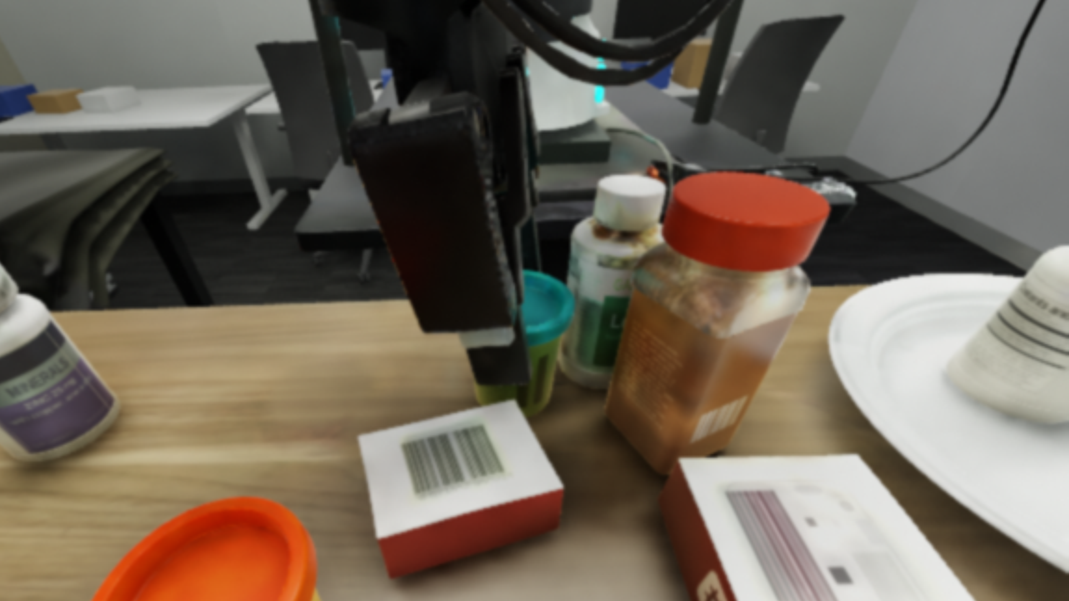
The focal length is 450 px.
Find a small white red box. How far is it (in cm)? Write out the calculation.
Location: (450, 508)
Edges: (371, 508), (546, 456)
Size in the image = sqrt((546 - 371)^2 + (508 - 456)^2) = 183 px
Actual size: about 6.3 cm
Depth = focal length * actual size / size in the image = 450 * 6.3 / 183 = 15.5 cm
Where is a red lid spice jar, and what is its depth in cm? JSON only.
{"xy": [703, 361], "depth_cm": 14.9}
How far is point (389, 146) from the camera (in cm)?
9.3
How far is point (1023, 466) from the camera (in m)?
0.184
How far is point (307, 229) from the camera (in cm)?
47.3
